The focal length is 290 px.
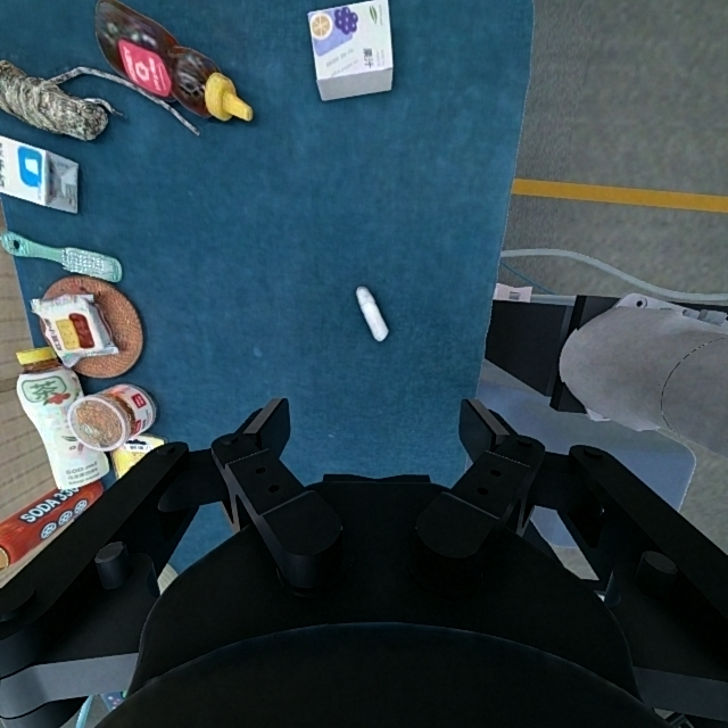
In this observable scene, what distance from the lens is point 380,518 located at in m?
0.069

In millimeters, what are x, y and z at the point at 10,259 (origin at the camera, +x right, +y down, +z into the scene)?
(-1005, -296, 831)

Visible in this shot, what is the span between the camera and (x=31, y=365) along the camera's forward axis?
0.419 meters

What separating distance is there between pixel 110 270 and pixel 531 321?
668mm

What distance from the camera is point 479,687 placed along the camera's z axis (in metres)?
0.021

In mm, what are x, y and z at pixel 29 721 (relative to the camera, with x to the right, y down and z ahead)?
(-57, 61, 50)

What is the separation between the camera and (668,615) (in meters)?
0.055

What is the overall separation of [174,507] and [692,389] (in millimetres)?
395

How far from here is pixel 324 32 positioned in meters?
0.320

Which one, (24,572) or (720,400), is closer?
(24,572)

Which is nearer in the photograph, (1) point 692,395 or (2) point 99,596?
(2) point 99,596

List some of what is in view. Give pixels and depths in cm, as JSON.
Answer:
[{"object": "brown squeeze bottle", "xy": [158, 67], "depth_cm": 33.0}, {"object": "green brush", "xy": [82, 261], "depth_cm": 40.9}]

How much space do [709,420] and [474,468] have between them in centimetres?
31.6

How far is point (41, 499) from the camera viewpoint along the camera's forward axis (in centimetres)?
45.1

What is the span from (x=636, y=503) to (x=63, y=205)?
621 millimetres

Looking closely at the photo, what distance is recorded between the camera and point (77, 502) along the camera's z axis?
478mm

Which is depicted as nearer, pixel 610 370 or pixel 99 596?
pixel 99 596

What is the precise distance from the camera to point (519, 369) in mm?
540
